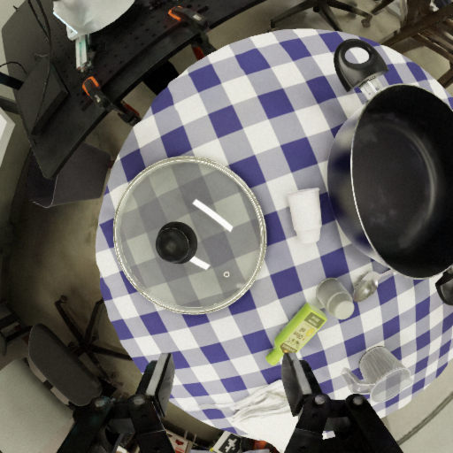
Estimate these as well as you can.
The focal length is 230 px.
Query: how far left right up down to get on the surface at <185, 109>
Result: 0.065 m left / 0.232 m up
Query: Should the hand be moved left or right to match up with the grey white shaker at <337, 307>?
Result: right
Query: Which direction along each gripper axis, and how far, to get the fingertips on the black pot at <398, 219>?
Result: 0.278 m right / 0.067 m up / 0.176 m forward
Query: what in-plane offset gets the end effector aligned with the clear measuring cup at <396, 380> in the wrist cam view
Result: 0.313 m right / 0.219 m down
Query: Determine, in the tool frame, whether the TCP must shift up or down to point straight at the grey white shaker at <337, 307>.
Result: down
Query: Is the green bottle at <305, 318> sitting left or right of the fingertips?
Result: right
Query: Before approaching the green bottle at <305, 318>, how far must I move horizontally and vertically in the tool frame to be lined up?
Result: 0.116 m right / 0.080 m down
